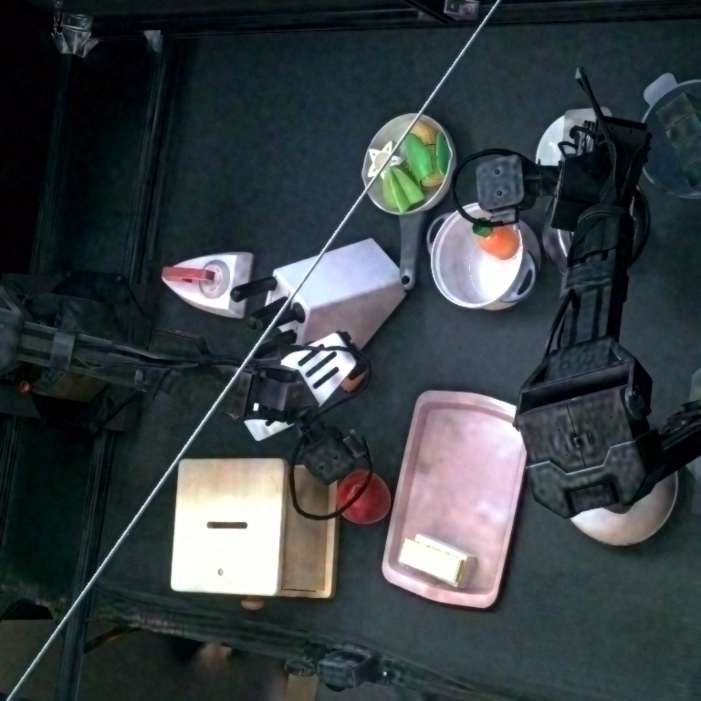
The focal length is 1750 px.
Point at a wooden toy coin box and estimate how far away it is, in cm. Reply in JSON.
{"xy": [261, 552], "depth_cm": 191.1}
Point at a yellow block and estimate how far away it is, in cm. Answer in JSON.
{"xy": [439, 563], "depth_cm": 186.6}
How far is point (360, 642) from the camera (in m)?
1.952
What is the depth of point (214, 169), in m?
2.180
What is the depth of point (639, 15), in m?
1.846
